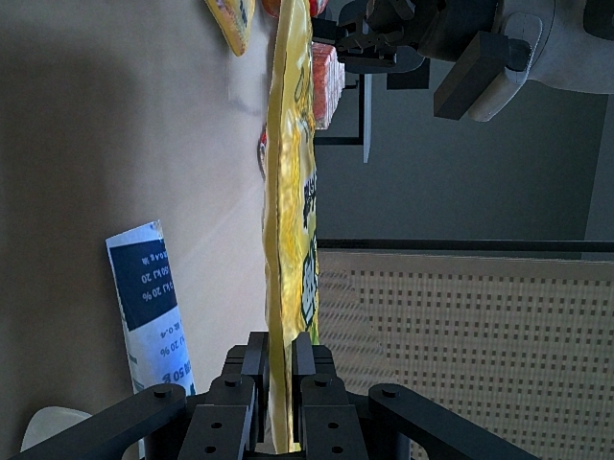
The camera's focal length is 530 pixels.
camera-to-surface at [196, 11] distance ... 417 mm
range to the white capped container at pixel [144, 341] ... 302 mm
camera depth of the surface at [290, 225] ... 177 mm
camera-to-surface at [37, 359] distance ... 235 mm
the surface at [196, 11] → the white capped container at pixel [144, 341] length ... 263 mm
nearer item, the surface at [71, 374] vs the surface at [311, 427] ... the surface at [311, 427]
